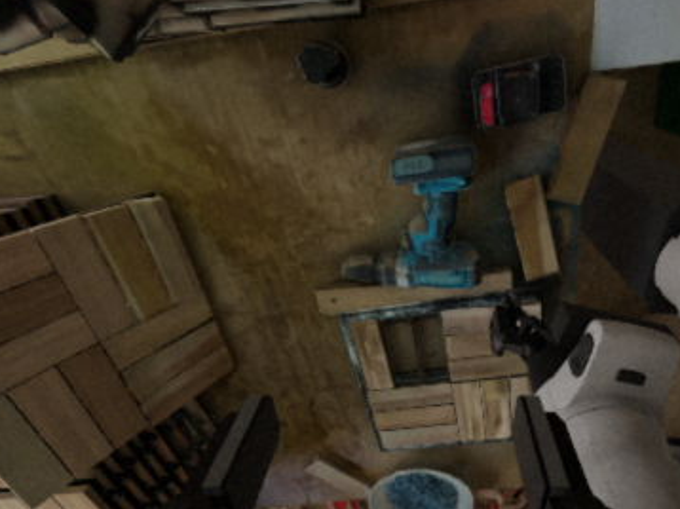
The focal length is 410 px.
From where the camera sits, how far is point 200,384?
2.216 ft

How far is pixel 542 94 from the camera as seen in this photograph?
0.443 metres

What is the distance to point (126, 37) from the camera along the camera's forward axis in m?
0.347

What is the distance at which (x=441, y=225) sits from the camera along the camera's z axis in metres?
0.511

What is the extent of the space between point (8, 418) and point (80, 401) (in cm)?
6.8

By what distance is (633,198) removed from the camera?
1.946 feet

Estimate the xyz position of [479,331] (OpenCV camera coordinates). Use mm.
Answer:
(221, 119, 593)

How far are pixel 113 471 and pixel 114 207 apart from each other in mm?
381

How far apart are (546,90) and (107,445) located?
0.696 m

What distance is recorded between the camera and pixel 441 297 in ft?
1.957

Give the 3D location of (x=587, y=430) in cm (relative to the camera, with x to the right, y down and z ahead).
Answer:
(16.6, 11.6, 23.2)

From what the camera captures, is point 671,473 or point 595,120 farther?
point 595,120

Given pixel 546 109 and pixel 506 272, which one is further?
pixel 506 272

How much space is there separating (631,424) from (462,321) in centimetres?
37.1

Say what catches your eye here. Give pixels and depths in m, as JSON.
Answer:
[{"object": "wood panel", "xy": [31, 331], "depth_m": 0.527}, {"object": "dark brown slats", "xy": [137, 489], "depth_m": 0.670}, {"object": "blue cordless drill", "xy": [416, 264], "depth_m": 0.537}]

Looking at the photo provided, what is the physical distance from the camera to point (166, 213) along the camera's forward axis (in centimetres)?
61.4

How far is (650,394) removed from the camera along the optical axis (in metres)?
0.240

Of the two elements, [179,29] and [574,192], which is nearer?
[179,29]
